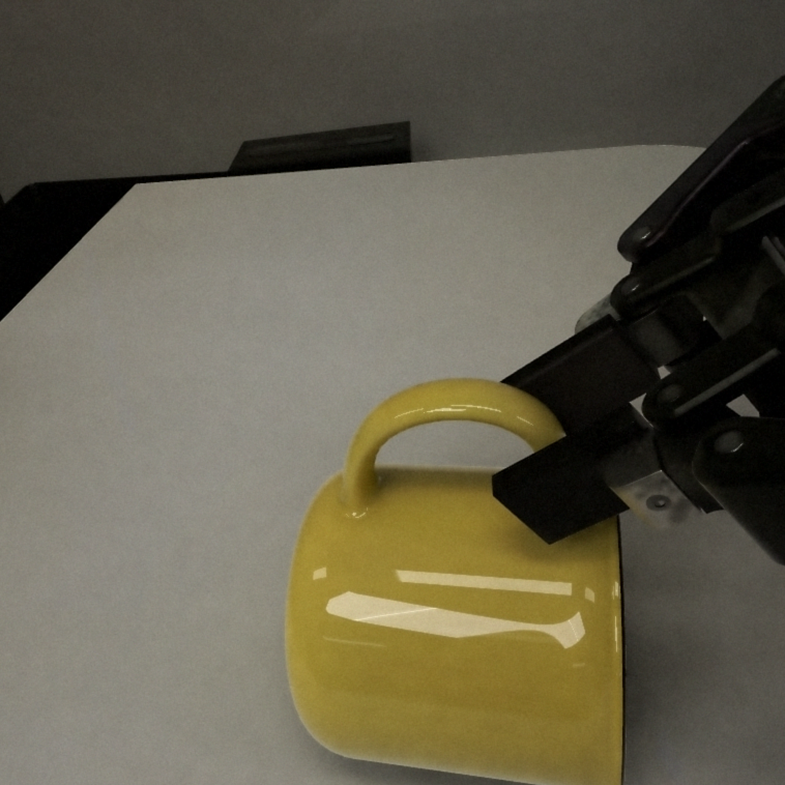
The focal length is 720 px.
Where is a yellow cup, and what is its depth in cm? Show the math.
Pixel: (441, 671)
Endpoints: (455, 378), (455, 773)
Size in the image = 773 − 378 = 395 px
Actual size ≈ 10.3 cm
Distance from the camera = focal length × actual size ÷ size in the image = 720 × 10.3 ÷ 395 = 18.8 cm
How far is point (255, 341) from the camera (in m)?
0.45
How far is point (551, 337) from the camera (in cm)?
40.1
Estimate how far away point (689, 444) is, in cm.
13.3
